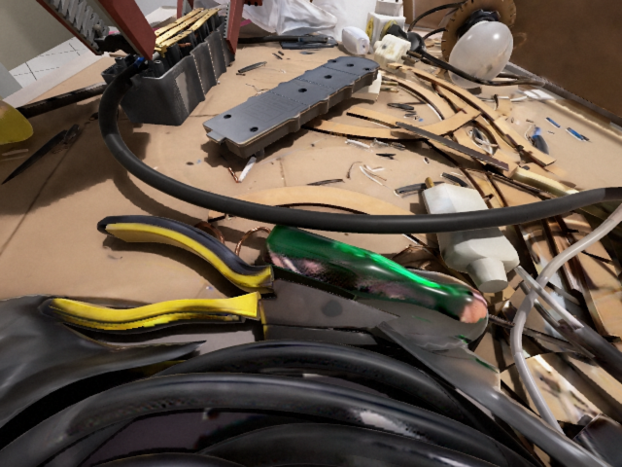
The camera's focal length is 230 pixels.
Q: For a two-finger grasp, how wide is the green handled screwdriver at (315, 250)?
A: 19 mm
Q: What is the true length of the green handled screwdriver at (315, 250), not its size in pixels?
a. 186 mm b. 95 mm
A: b
Q: Which sits in front relative to the camera, the long curved tan strip at (490, 118) or the brass contact strips at (161, 47)?
a. the brass contact strips b. the long curved tan strip
A: a
Q: How far is the green handled screwdriver at (315, 250) from me, looking through this camera?
a. 100 mm b. 63 mm c. 157 mm
A: a
